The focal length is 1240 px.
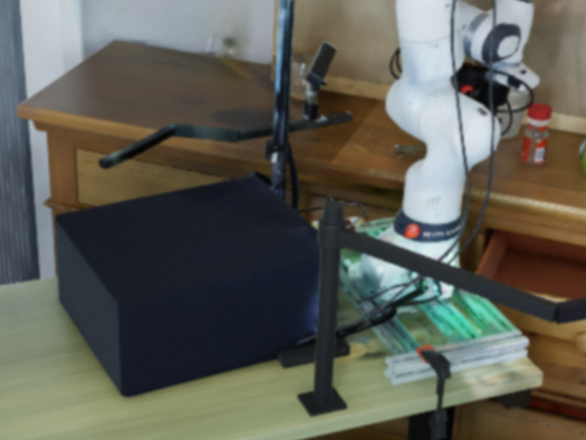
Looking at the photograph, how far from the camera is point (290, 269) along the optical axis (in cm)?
218.9

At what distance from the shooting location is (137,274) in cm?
214.4

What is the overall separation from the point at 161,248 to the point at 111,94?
3.088 ft

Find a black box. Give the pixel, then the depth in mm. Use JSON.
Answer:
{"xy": [182, 298], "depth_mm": 2104}

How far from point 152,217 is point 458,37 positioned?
0.652 m

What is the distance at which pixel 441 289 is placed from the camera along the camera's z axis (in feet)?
7.700

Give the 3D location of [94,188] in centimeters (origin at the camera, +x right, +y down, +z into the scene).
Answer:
(-49.2, -7.8, 307.6)

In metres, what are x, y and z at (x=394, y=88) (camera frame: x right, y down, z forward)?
(0.189, -0.244, 2.326)

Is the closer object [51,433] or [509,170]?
[51,433]

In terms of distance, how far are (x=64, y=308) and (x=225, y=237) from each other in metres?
0.363

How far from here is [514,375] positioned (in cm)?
225.7

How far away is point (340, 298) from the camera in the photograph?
8.086 feet

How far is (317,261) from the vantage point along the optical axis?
87.04 inches

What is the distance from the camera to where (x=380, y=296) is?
2.364m

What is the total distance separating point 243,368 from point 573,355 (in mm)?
727

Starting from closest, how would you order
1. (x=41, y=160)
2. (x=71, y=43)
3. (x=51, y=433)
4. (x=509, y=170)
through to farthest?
(x=51, y=433) < (x=509, y=170) < (x=71, y=43) < (x=41, y=160)

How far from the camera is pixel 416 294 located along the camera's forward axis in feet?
7.601

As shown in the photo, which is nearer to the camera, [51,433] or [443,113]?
[51,433]
